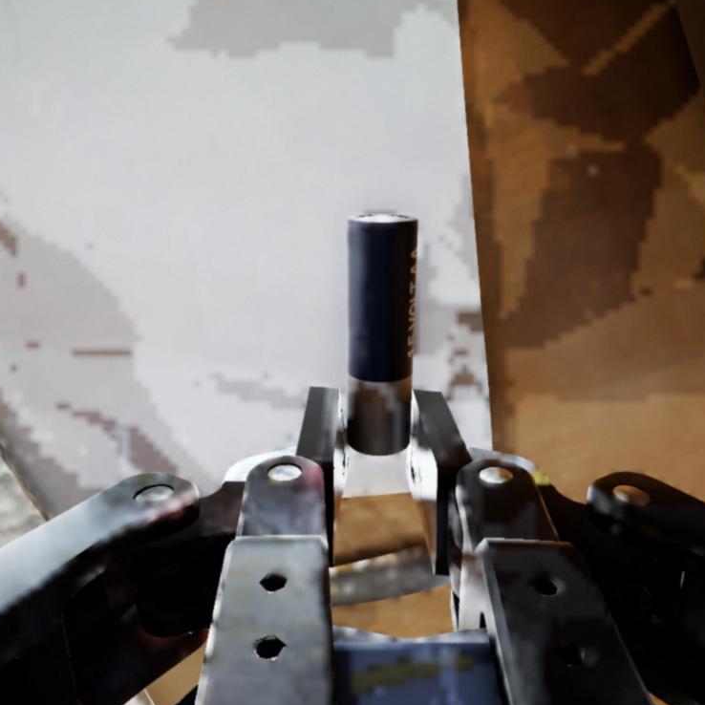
### The point at (611, 171) and the thick battery at (375, 410): which is further from the camera?
A: the point at (611, 171)
B: the thick battery at (375, 410)
A

### Give me the depth of the point at (440, 206).
A: 52.4 cm
B: 98.2 cm
C: 27.9 cm
D: 14.9 cm
D

### Is the point at (483, 496) in front of the point at (693, 328), as seen from the camera?
A: No
B: Yes
B

